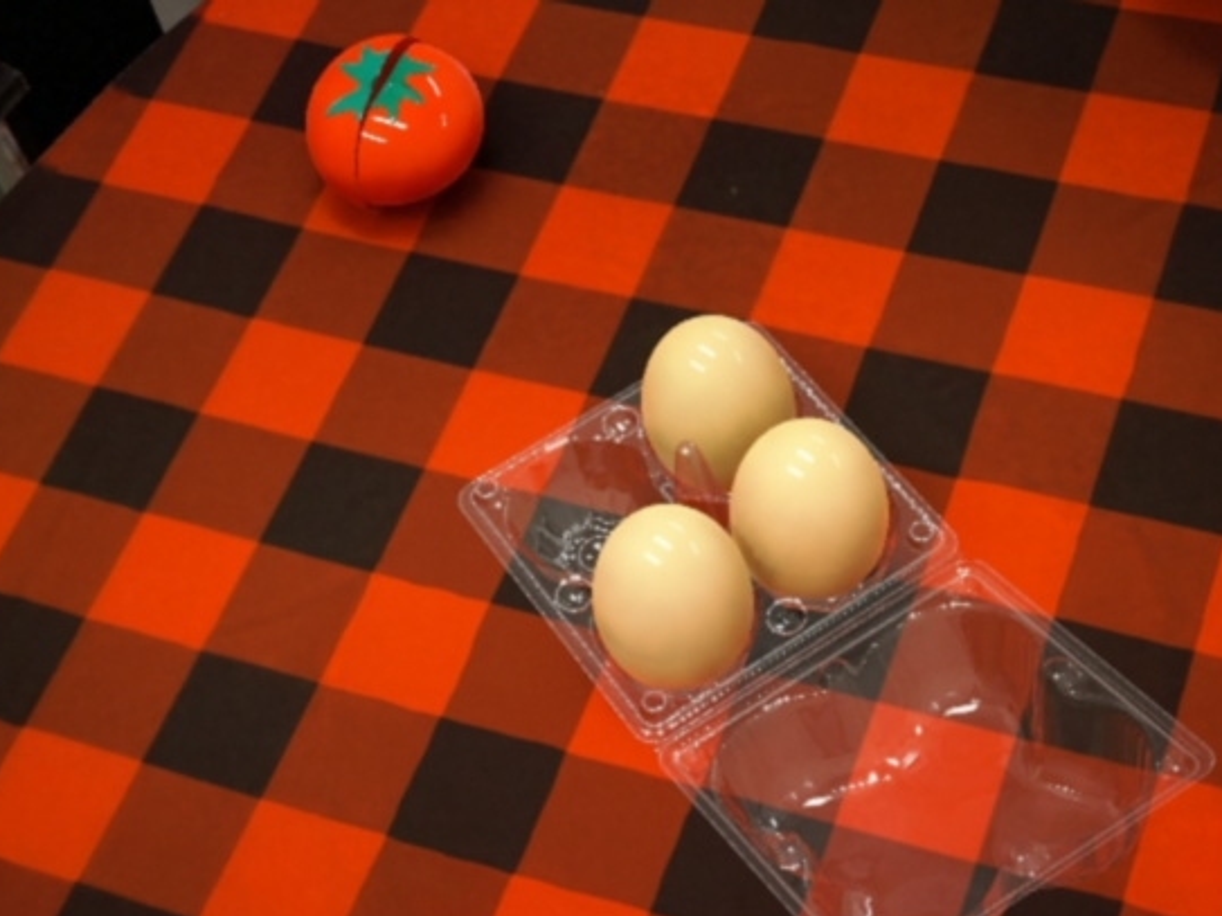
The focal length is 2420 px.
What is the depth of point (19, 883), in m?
0.692
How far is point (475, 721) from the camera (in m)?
0.700
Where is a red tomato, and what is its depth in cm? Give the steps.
Position in the image: (345, 113)
Edge pixels: (336, 190), (374, 38)
Size in pixels = √((374 − 336)² + (190 − 38)²) = 157 px
True size ≈ 5.2 cm
Distance = focal length × true size ÷ size in pixels = 2420 × 5.2 ÷ 157 = 80.2 cm
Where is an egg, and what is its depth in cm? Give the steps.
Position in the image: (647, 622)
Edge pixels: (591, 596), (753, 596)
Size in pixels = 753 − 591 = 162 px
True size ≈ 4.4 cm
Distance = focal length × true size ÷ size in pixels = 2420 × 4.4 ÷ 162 = 65.7 cm
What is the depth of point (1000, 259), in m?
0.766
